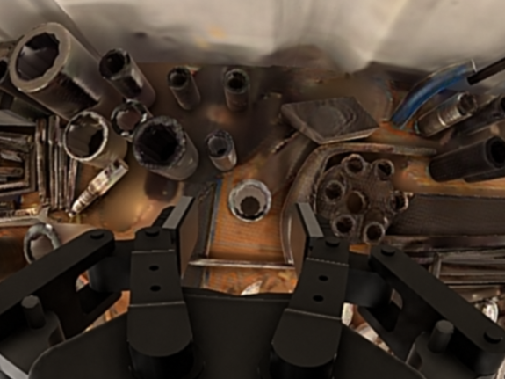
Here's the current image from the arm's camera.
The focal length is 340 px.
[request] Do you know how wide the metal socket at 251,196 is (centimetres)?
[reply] 1.8 cm
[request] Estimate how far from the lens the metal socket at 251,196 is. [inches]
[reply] 8.6 in
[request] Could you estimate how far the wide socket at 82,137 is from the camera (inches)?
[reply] 8.7 in
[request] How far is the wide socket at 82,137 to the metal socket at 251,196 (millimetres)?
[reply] 128 mm
